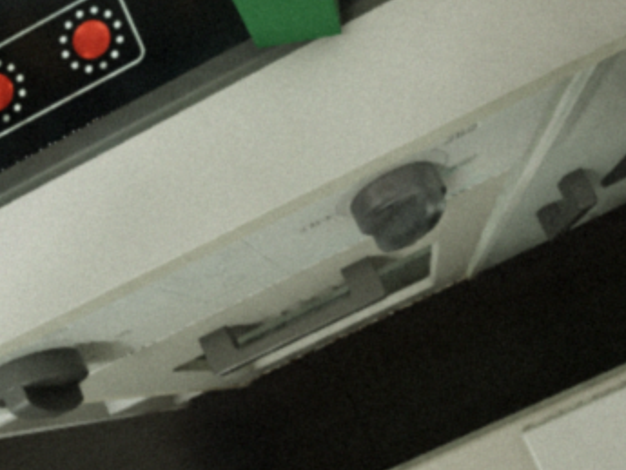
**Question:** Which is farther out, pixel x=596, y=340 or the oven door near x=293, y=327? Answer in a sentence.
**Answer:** Between pixel x=596, y=340 and the oven door near x=293, y=327, the one lying at greater depth is pixel x=596, y=340.

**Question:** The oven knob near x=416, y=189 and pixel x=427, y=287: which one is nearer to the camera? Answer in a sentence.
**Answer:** Of the oven knob near x=416, y=189 and pixel x=427, y=287, the lower depth value goes to the oven knob near x=416, y=189.

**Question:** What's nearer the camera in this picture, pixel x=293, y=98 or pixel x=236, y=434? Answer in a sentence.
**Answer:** Looking at pixel x=293, y=98 and pixel x=236, y=434, the camera sits closer to pixel x=293, y=98.

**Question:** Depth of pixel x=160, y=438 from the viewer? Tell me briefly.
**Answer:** Pixel x=160, y=438 appears at a camera distance of 73.5 centimetres.

